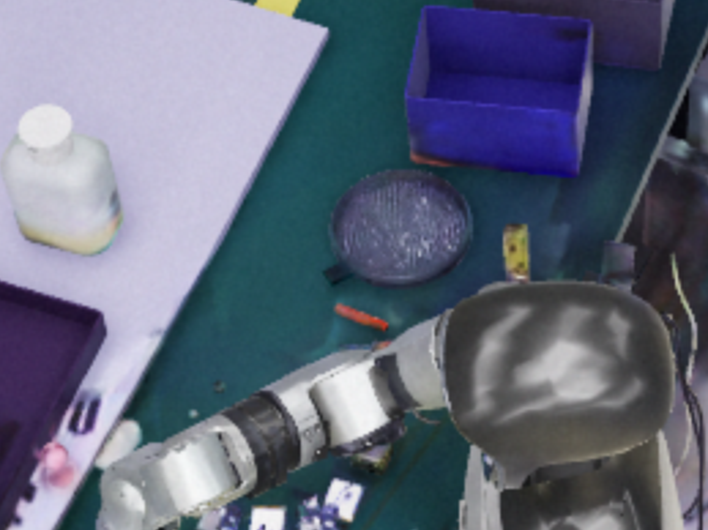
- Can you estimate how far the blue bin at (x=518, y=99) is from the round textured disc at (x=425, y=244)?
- 18 cm.
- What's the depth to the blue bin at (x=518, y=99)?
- 226 cm.
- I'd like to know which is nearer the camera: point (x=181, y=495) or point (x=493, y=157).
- Point (x=181, y=495).
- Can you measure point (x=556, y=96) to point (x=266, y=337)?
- 35 cm.
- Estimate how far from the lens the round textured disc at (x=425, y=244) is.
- 216 cm.
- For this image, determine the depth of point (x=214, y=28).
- 232 cm.
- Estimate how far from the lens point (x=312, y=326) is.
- 214 cm.
